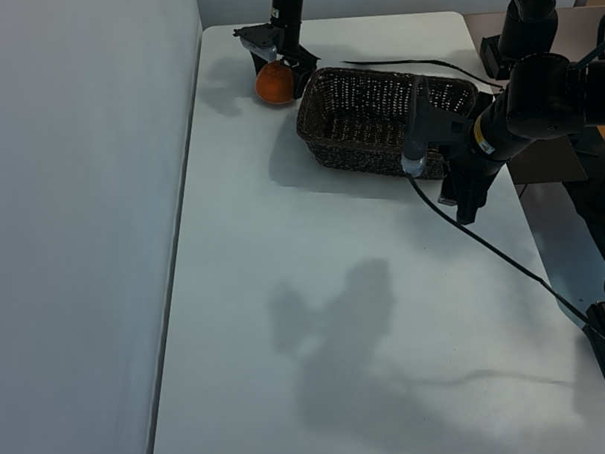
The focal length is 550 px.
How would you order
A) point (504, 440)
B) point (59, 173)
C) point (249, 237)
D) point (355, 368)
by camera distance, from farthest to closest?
1. point (249, 237)
2. point (355, 368)
3. point (504, 440)
4. point (59, 173)

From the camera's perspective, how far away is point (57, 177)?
0.51 m

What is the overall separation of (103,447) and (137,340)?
15.7 centimetres

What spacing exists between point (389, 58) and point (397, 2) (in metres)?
0.22

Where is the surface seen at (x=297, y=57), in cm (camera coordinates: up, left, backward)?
(31.7, 1.0, -102.7)

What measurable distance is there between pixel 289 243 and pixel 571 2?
982 millimetres

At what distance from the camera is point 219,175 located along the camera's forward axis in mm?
1001

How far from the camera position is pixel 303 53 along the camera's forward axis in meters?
1.03

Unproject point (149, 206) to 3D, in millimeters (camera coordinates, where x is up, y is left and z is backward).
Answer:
(30, 224, -802)

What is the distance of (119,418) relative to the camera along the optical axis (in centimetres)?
63.7

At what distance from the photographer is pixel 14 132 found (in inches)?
17.07

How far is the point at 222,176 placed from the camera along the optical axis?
999mm

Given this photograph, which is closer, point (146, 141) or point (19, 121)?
point (19, 121)

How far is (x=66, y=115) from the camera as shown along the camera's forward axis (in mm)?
532

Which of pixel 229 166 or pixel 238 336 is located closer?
pixel 238 336

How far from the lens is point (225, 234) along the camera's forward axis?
92.0 centimetres

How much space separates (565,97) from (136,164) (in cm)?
53.2
